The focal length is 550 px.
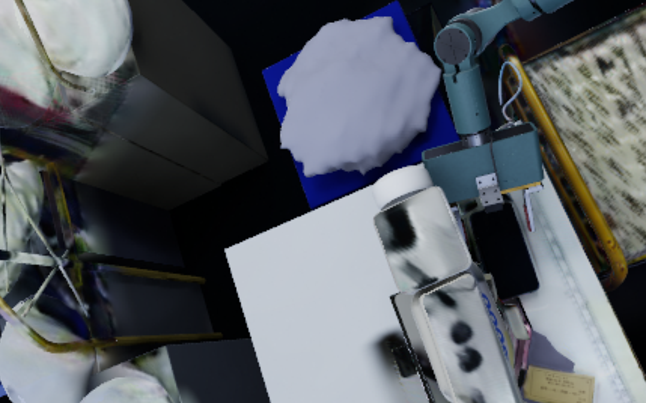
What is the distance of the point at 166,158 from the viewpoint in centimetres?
156.6

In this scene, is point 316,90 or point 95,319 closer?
point 316,90

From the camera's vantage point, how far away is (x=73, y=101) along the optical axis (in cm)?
122.5

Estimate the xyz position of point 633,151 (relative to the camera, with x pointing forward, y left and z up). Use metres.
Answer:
(1.027, -0.567, 0.091)

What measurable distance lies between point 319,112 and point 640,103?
59.1 cm

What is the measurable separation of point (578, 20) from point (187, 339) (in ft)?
4.750

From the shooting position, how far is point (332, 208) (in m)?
0.947

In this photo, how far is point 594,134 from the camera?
3.446ft

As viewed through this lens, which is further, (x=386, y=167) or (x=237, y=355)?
(x=237, y=355)

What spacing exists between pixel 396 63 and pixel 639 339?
38.92 inches

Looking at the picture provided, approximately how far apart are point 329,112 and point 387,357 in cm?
44.6

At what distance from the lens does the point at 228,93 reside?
1.713m

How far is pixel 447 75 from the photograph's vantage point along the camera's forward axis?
0.737m

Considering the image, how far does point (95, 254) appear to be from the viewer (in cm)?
145.1

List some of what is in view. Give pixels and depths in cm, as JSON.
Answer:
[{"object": "white sewing machine", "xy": [457, 357], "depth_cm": 63.8}, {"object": "tan paper card", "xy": [547, 387], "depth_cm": 78.7}, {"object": "grey purple scrap", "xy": [542, 358], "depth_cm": 79.8}]

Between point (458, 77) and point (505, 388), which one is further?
point (458, 77)

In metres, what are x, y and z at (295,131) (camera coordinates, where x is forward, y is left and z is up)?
(1.033, 0.051, 0.130)

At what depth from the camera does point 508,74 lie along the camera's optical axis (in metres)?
1.102
